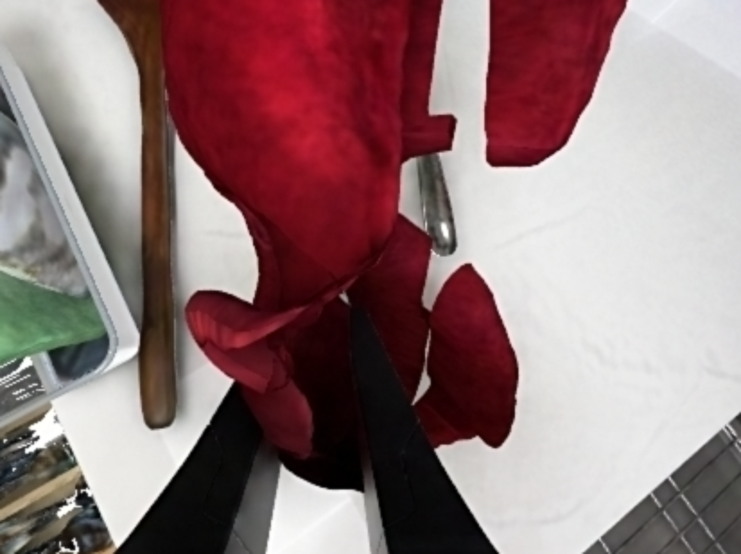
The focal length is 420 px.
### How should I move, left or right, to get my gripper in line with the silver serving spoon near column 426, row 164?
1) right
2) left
1

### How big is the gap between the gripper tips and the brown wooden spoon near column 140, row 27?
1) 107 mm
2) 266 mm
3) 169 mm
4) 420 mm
2

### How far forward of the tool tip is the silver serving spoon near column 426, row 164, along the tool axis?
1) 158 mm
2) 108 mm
1

